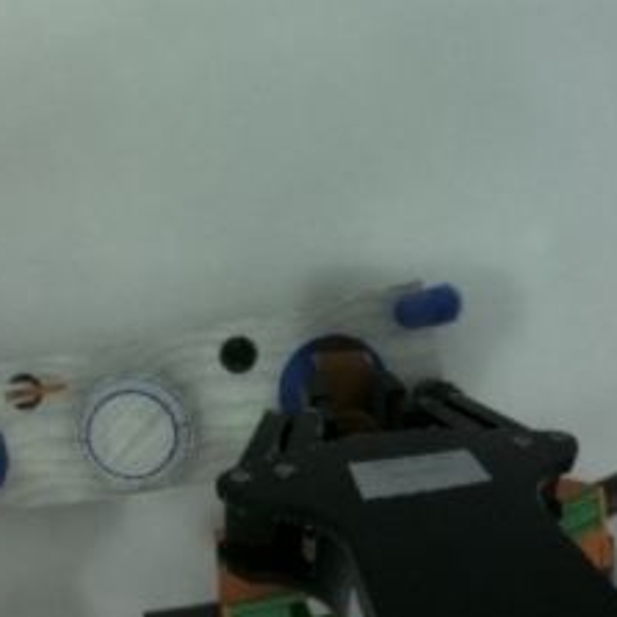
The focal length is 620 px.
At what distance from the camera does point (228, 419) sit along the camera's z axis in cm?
22.1

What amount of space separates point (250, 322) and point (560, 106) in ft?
0.693

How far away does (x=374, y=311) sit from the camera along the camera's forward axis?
9.18 inches

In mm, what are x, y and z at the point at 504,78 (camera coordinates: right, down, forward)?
(109, -116, 301)

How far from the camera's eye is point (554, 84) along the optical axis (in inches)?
12.09

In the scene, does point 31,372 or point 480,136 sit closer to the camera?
point 31,372

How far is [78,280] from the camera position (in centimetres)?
25.5

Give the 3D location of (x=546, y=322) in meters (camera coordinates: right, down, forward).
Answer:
(0.119, 0.010, 0.294)

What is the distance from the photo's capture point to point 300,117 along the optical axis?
0.279m

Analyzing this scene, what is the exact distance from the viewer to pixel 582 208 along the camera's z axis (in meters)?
0.303

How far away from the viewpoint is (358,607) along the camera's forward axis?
104mm

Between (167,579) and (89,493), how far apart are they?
7.1 centimetres

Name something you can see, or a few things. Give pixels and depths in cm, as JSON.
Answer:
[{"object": "igloo", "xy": [156, 427], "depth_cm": 18.8}]

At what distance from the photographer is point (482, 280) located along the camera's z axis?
0.289 m

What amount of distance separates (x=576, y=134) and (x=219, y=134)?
7.60 inches

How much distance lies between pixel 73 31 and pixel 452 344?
23.7 cm
